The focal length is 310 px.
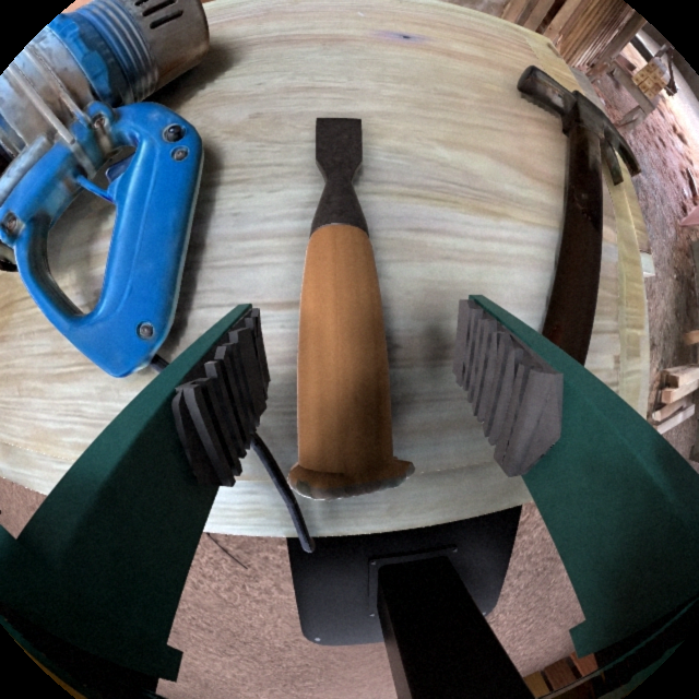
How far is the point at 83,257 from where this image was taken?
13.7cm

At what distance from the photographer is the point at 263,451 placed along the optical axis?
0.133m

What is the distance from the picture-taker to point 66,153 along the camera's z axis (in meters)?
0.081

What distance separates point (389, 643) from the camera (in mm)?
328

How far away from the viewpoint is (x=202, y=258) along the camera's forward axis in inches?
5.68

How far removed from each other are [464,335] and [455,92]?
0.663ft

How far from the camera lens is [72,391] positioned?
13.7 centimetres

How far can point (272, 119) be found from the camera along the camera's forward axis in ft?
0.479

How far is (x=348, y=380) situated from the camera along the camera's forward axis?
10.8 cm

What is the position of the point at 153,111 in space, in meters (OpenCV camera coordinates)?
(-0.102, -0.124, 0.102)

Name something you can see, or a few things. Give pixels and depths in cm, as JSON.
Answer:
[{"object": "wooden handled chisel", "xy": [353, 416], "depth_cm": 10.6}]

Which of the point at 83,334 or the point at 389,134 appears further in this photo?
the point at 389,134

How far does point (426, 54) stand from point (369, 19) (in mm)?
67

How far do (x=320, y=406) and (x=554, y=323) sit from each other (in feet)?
0.432

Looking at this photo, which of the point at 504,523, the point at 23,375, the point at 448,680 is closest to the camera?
the point at 23,375

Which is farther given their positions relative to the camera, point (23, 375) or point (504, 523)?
point (504, 523)

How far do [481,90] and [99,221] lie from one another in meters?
0.283

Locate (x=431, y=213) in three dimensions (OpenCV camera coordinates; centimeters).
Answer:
(4.5, -7.5, 15.3)
